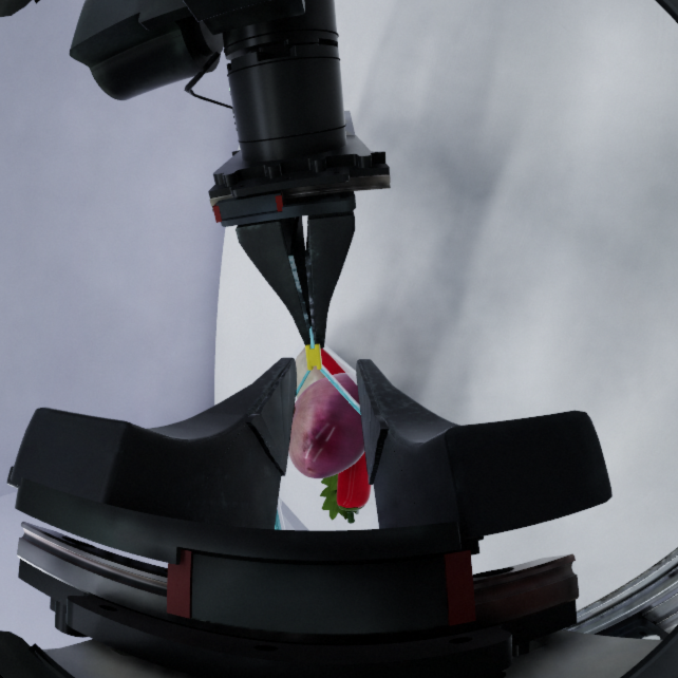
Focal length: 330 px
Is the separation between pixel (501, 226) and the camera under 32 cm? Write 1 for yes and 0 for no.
1
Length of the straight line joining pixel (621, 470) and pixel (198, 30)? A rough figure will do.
39 cm
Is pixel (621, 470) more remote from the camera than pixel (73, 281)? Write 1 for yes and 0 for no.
0
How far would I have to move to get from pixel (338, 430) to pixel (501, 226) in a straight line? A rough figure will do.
19 cm
